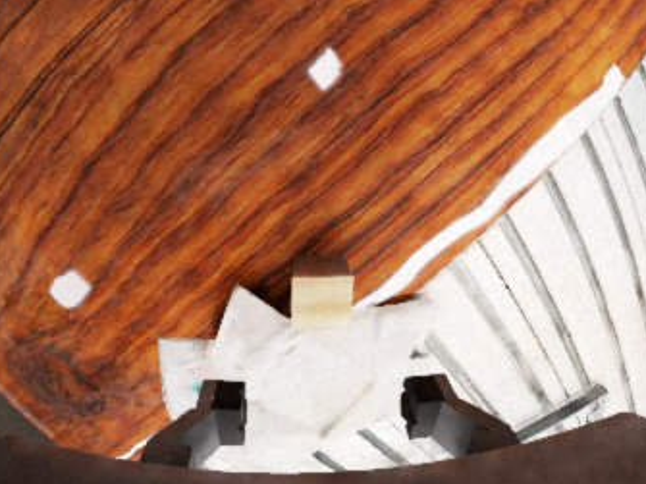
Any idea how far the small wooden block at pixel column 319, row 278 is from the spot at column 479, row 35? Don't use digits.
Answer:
Six inches
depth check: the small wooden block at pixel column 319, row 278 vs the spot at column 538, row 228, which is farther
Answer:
The spot at column 538, row 228
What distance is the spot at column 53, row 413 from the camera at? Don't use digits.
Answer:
Nine inches
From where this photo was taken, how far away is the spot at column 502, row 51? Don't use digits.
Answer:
Seven inches
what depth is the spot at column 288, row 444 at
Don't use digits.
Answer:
Ten inches
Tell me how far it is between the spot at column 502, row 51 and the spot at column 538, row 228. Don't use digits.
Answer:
Four inches
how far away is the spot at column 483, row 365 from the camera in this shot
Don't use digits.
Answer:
Ten inches
